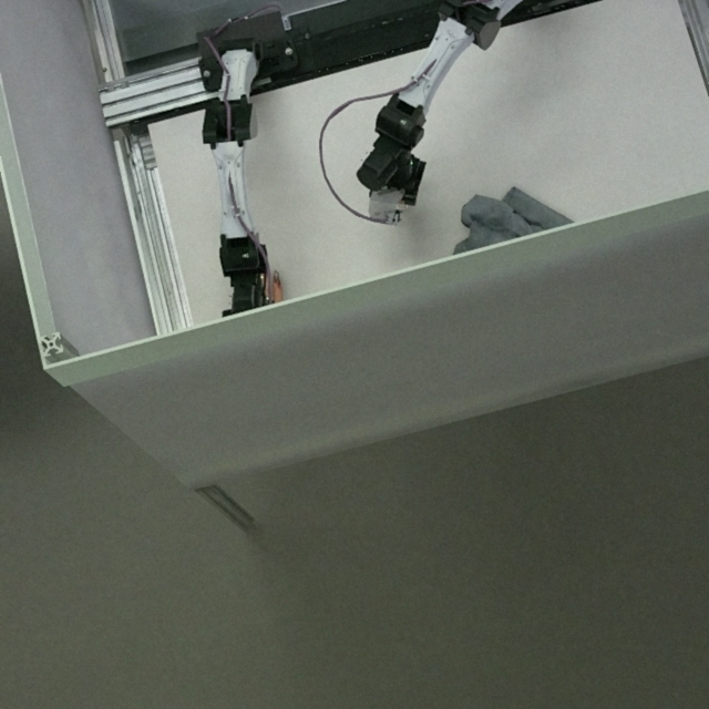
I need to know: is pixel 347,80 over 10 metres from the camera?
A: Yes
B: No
B
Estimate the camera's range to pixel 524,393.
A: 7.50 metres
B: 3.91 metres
B
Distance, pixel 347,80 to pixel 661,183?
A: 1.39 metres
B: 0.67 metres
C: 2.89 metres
B
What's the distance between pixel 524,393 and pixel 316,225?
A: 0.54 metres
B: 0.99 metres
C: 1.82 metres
A
